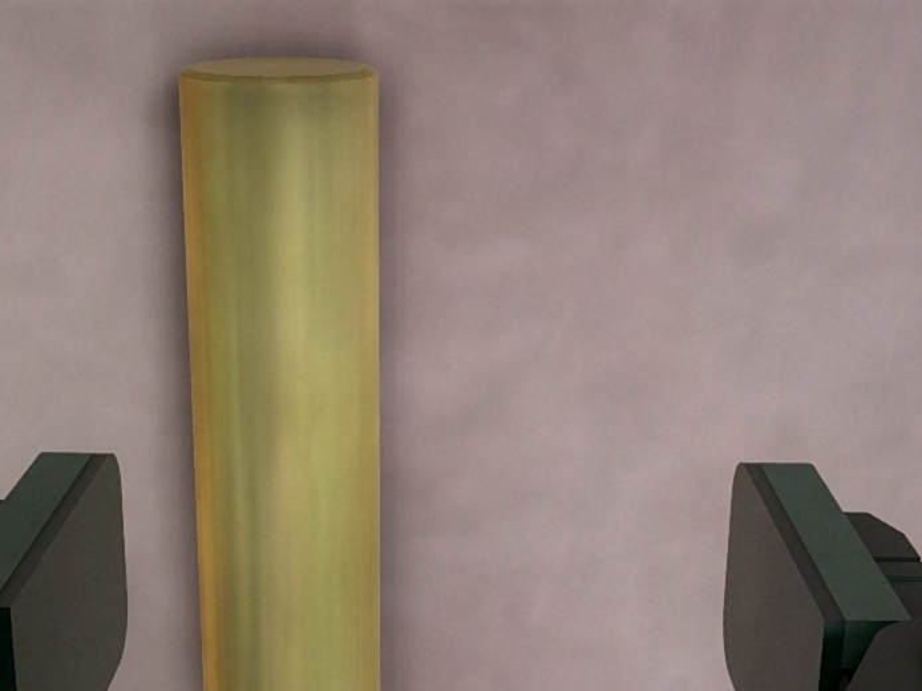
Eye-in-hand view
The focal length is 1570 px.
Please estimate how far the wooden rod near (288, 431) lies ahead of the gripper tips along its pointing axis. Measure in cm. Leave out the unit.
4.9
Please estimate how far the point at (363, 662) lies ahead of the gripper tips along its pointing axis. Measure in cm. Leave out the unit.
5.5
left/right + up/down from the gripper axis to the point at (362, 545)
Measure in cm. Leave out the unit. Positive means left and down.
[1.0, 2.3]
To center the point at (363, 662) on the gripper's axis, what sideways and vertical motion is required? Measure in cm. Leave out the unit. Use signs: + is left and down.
[1.0, 4.1]
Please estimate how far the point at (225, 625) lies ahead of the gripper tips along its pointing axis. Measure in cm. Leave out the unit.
5.1
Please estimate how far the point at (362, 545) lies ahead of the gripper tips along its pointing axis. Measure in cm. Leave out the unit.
5.5
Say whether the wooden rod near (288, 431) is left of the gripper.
yes
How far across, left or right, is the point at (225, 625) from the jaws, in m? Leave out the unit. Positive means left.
0.028
